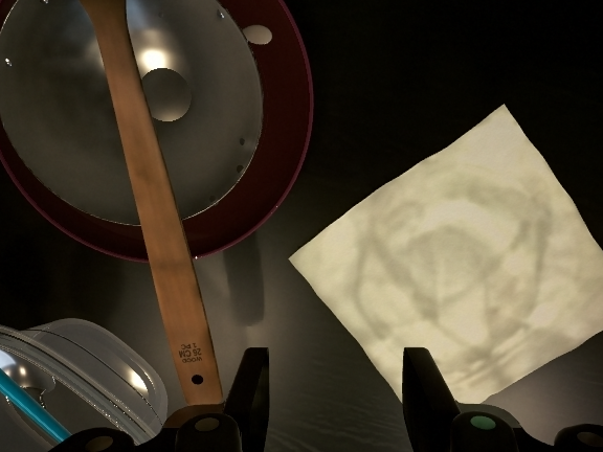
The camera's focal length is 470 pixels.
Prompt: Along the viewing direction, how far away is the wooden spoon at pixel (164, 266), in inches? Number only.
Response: 9.5

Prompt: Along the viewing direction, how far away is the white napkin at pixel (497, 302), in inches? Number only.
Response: 11.8

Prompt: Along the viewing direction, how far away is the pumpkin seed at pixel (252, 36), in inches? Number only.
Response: 10.6

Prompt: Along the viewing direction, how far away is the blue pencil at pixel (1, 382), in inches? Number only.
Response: 9.7

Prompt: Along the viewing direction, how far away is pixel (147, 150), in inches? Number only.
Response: 8.8

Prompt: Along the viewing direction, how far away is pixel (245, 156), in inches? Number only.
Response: 9.8

